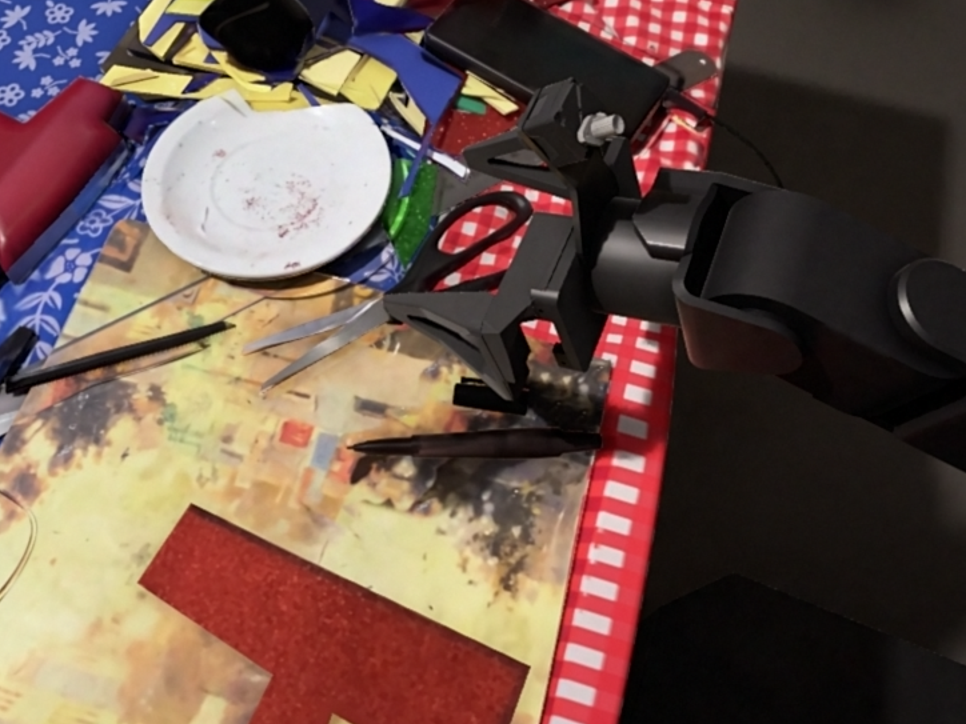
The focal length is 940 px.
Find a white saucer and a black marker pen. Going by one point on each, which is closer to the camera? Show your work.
White saucer: pixel (299, 172), depth ~ 60.4 cm
Black marker pen: pixel (463, 444), depth ~ 50.7 cm
Comparison: 50.7 < 60.4
Closer to the camera: black marker pen
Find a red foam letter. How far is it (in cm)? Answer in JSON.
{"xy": [400, 704], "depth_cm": 45.3}
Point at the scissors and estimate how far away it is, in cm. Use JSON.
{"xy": [443, 266], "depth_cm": 57.0}
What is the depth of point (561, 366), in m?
0.455
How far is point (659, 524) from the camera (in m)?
1.252
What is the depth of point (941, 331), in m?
0.377
